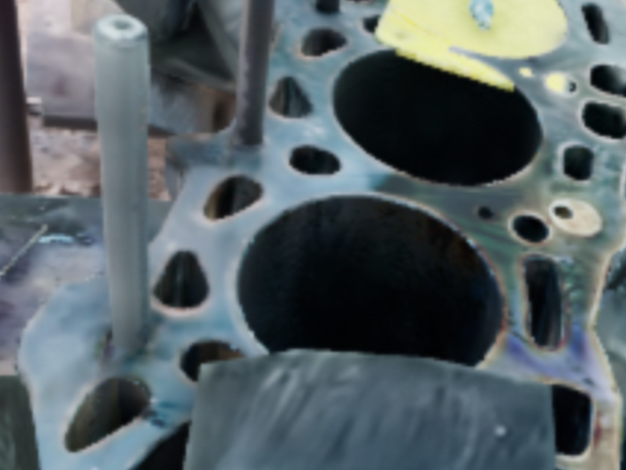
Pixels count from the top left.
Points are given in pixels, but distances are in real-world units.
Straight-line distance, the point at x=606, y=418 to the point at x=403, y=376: 60 millimetres.
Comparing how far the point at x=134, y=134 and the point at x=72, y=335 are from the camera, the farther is the point at x=72, y=335.
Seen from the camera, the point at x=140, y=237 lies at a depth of 228 millimetres.
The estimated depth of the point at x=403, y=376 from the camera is 243 millimetres.
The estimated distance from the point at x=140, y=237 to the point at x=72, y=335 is 43 millimetres.
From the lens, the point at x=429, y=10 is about 385 millimetres away.
